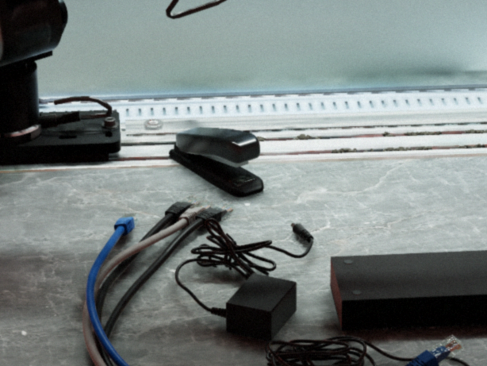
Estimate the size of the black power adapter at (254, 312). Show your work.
Real size ≈ 6.1 cm
Edges: (230, 333), (293, 281)
Apparent size = √((293 − 230)² + (333 − 281)²) = 82 px
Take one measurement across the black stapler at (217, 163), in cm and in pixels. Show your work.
Real size ≈ 4.8 cm
Edges: (214, 184), (223, 128)
Apparent size = √((223 − 214)² + (184 − 128)²) = 57 px
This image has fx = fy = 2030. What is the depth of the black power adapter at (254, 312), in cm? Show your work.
Distance = focal length × real size ÷ apparent size = 2030 × 6.1 ÷ 82 = 151.0 cm
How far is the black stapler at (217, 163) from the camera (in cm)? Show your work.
Distance = focal length × real size ÷ apparent size = 2030 × 4.8 ÷ 57 = 170.9 cm
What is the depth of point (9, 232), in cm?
161.2
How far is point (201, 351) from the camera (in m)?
1.442
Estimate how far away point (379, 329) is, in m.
1.467
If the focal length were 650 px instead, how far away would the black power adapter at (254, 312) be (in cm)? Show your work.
Distance = focal length × real size ÷ apparent size = 650 × 6.1 ÷ 82 = 48.4 cm
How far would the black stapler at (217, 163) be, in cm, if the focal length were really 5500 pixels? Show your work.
Distance = focal length × real size ÷ apparent size = 5500 × 4.8 ÷ 57 = 463.2 cm
